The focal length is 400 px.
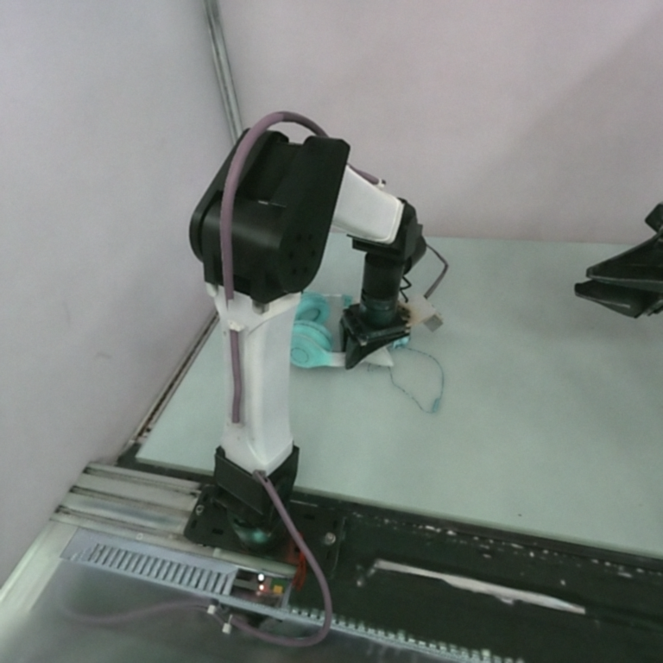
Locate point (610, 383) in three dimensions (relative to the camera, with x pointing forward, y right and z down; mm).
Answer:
(652, 458, 86)

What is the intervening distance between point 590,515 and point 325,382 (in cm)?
41.9

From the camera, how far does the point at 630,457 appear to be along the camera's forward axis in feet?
1.834

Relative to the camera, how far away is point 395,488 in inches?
21.82

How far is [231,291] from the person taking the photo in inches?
11.91

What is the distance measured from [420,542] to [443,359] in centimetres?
31.9

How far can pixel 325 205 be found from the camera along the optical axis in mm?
311

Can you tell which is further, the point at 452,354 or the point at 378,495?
the point at 452,354

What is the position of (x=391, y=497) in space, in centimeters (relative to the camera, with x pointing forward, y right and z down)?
(54.5, 8.2, 22.8)

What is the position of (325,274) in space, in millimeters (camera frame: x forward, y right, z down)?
(938, -13, -133)

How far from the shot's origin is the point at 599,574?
461 mm

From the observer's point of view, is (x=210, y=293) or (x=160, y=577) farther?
(x=160, y=577)

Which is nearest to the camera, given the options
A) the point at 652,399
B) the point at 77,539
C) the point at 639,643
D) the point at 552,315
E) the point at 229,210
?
the point at 229,210

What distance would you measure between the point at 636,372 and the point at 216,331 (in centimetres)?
76.7

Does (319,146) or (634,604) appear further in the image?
(634,604)

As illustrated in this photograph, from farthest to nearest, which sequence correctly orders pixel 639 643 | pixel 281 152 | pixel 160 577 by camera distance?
pixel 160 577, pixel 639 643, pixel 281 152

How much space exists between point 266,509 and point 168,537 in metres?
0.214

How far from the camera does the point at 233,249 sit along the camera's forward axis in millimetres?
300

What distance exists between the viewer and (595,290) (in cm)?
51.8

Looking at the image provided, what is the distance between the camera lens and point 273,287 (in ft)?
0.999

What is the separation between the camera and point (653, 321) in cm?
74.6

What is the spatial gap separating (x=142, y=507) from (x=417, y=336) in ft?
1.761

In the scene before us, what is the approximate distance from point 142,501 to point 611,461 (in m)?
0.669
